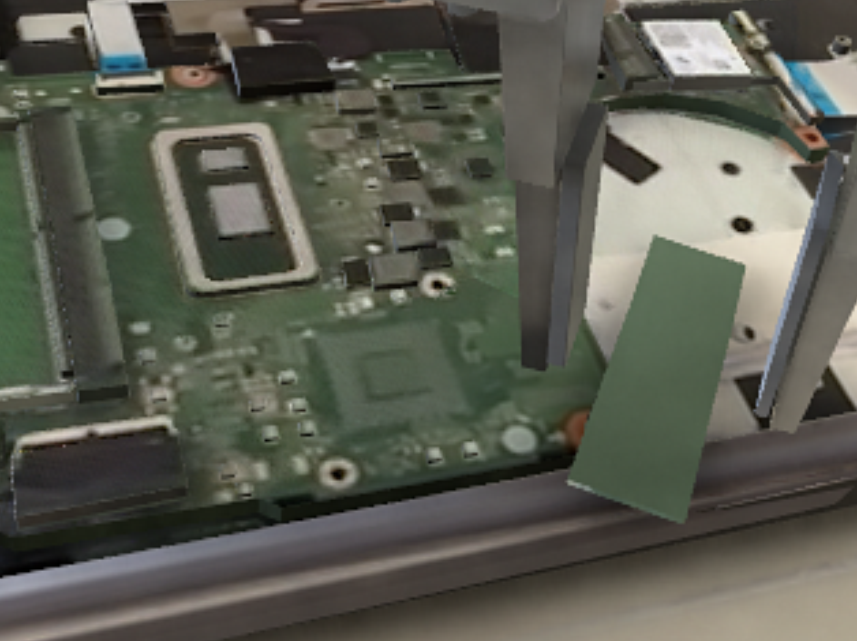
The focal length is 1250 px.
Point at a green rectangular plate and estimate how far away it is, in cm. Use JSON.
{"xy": [634, 465], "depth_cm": 20.4}
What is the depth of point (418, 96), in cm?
26.9
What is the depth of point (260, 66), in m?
0.263
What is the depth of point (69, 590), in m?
0.181
